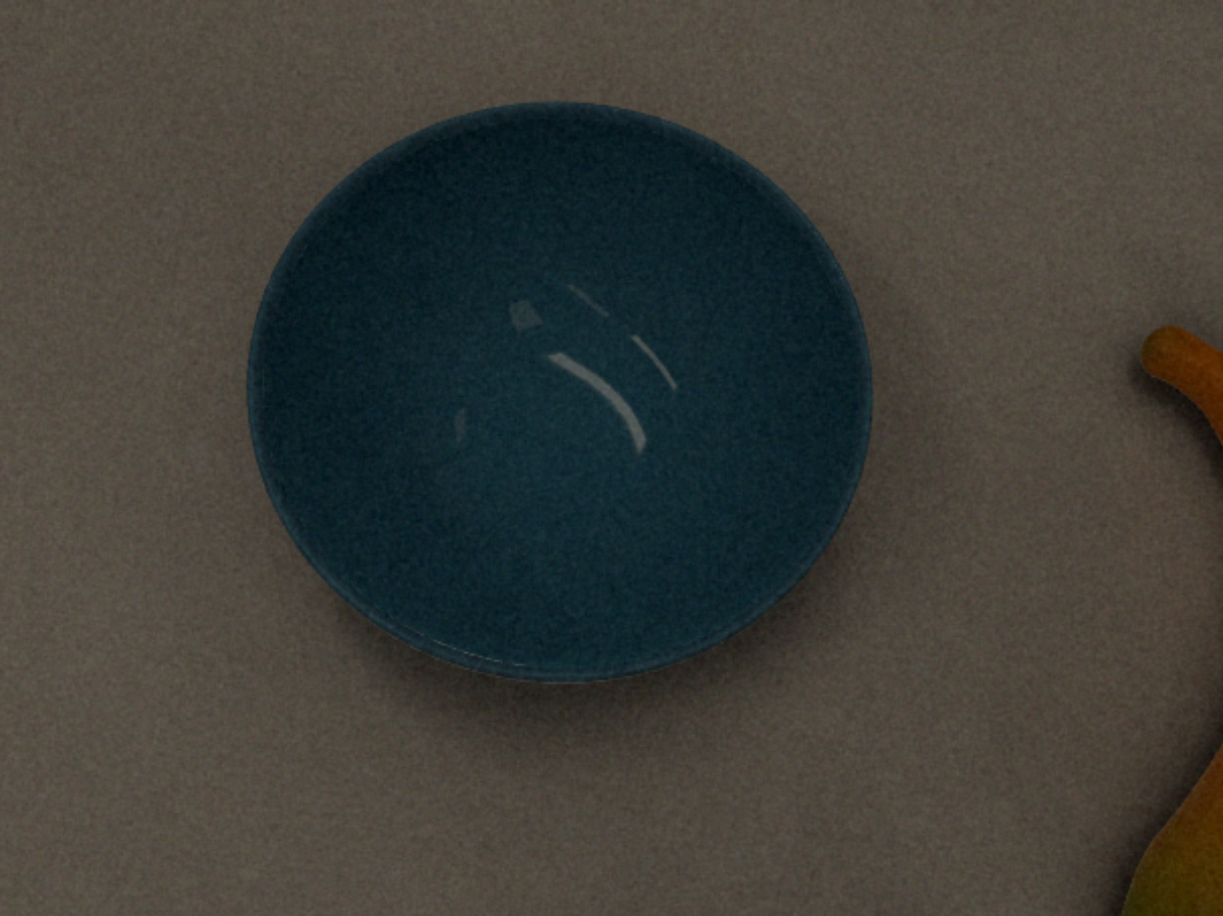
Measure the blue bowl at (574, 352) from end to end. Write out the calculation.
Physical span ≈ 14.8 cm
Edge pixels: (246, 392), (873, 392)
Span in pixels = 873 - 246 = 627 px
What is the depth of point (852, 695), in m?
0.339
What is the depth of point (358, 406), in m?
0.321
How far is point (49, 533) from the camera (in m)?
0.328
